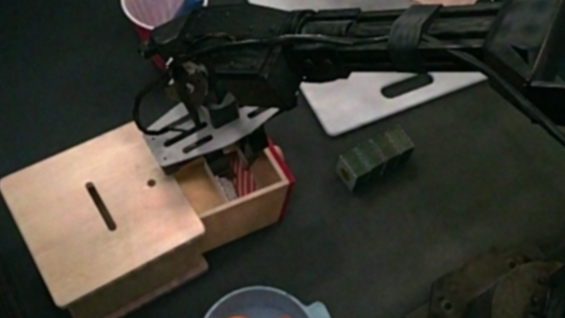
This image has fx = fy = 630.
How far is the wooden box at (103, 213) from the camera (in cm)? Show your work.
Real size ≈ 18.0 cm
Endpoints: (71, 148), (149, 303)
Size in pixels = √((149 − 71)² + (303 − 148)²) = 174 px
Depth = focal length × real size ÷ size in pixels = 630 × 18.0 ÷ 174 = 65.2 cm
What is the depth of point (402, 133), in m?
0.775
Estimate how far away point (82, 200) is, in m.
0.607
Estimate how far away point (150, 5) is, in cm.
78.6
